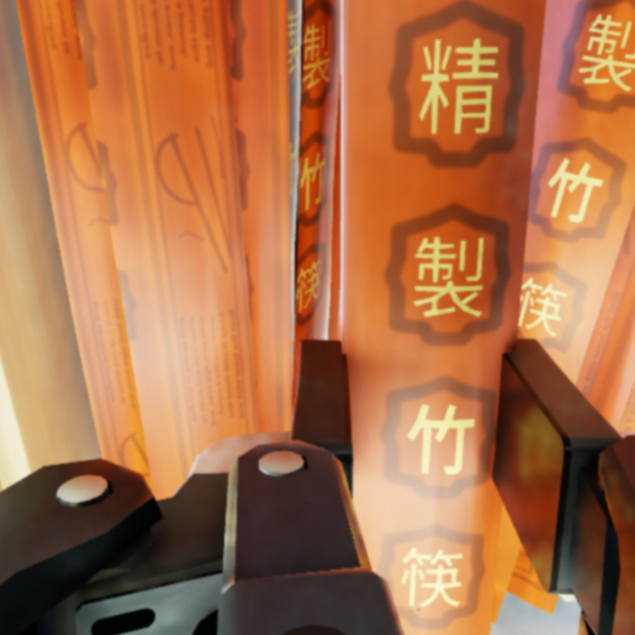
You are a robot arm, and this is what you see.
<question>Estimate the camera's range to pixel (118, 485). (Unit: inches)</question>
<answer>~2.6 inches</answer>
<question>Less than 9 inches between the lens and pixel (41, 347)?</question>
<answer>Yes</answer>
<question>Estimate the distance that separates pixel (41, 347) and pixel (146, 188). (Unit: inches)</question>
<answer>~1.8 inches</answer>
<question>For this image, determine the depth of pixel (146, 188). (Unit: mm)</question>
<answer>~137 millimetres</answer>
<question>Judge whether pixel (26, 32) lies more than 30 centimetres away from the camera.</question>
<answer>No</answer>
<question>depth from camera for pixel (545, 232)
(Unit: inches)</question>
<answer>~5.6 inches</answer>
